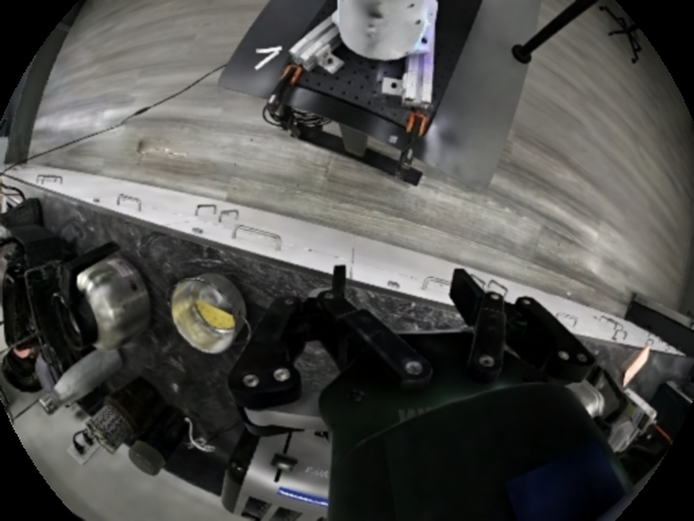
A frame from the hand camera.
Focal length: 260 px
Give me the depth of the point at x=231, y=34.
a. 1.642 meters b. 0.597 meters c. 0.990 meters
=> c.
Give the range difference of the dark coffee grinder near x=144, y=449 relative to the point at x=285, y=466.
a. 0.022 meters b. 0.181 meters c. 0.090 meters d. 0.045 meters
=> d.
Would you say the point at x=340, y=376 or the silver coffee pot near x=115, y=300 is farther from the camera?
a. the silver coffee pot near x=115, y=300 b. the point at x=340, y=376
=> a.
